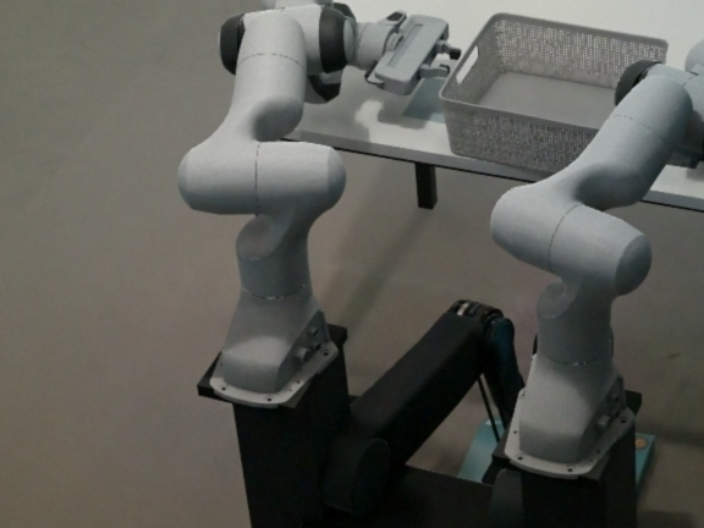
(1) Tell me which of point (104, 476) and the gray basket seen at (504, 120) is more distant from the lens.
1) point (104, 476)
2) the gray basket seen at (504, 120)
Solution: 1
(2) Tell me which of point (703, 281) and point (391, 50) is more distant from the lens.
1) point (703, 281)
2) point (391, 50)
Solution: 1
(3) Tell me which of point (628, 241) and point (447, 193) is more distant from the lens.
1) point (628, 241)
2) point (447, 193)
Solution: 2
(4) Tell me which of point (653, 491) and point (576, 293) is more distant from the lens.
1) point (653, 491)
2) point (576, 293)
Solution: 1
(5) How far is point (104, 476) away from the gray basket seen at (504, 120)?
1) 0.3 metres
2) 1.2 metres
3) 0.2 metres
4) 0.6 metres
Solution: 2
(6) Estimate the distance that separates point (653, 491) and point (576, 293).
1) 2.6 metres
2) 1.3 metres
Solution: 2
